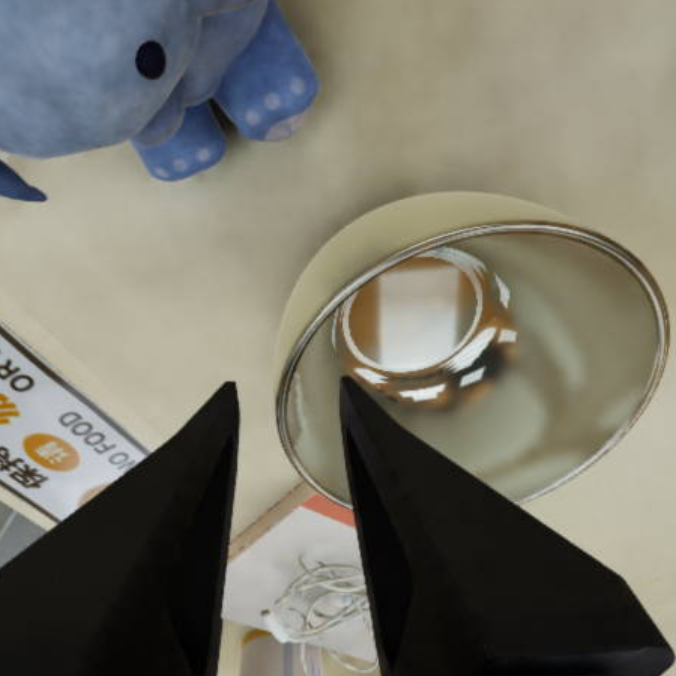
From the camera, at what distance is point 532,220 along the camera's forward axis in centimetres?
8.5

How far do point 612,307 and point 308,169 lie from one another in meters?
0.106

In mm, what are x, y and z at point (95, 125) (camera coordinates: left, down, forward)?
(42, -37, 58)

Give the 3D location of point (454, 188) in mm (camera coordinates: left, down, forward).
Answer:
(-42, -58, 144)

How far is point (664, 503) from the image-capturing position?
28.6 centimetres

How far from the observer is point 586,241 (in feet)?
0.293

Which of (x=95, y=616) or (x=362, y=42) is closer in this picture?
(x=95, y=616)

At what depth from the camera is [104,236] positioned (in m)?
0.134

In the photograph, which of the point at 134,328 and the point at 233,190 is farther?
the point at 134,328

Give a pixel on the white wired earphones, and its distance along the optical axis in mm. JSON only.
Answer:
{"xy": [346, 600], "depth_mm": 254}

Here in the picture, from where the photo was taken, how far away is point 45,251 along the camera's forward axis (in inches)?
5.26

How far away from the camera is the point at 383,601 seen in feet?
0.286

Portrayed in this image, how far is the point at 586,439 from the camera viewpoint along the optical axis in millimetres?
138

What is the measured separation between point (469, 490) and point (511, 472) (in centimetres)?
10.2

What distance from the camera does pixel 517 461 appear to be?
0.152m

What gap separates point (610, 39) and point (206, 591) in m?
0.195

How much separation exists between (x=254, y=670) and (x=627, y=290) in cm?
35.2

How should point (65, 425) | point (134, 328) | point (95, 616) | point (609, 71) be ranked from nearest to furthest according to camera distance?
point (95, 616) → point (609, 71) → point (134, 328) → point (65, 425)
